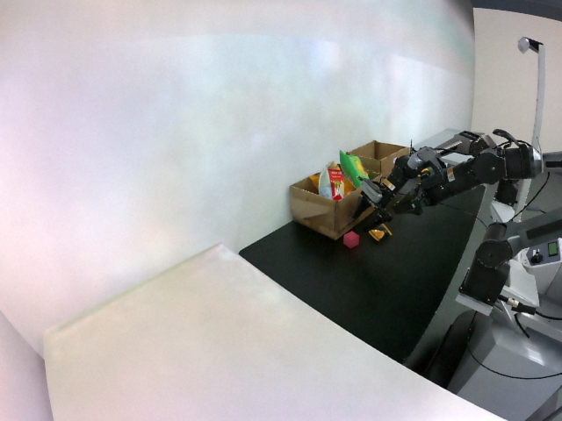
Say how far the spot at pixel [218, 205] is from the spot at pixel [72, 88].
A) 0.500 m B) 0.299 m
A
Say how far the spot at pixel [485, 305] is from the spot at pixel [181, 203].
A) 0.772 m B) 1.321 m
A
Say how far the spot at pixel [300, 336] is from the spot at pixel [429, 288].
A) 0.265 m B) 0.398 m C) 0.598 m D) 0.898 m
B
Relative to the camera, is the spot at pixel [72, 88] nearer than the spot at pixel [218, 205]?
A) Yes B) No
A
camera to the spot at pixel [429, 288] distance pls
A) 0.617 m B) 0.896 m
A
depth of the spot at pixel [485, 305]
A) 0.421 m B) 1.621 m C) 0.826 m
A
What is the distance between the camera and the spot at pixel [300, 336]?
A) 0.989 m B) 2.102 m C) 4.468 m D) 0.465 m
D
